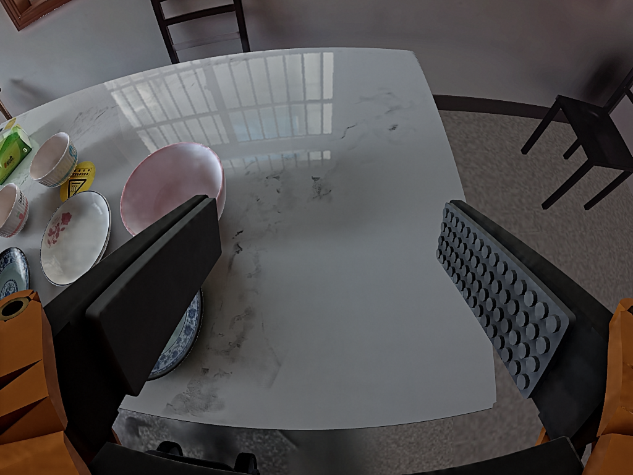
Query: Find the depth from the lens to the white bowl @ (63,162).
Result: Approx. 433 mm.
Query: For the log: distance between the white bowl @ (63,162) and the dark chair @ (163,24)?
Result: Approx. 828 mm.
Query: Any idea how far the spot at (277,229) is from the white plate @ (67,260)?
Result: Approx. 371 mm.
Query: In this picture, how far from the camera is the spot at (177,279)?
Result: Approx. 68 mm.
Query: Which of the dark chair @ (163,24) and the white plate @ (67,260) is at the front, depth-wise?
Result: The white plate.
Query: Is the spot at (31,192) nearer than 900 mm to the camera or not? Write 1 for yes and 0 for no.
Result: 1
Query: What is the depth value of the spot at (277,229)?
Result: Approx. 425 mm.
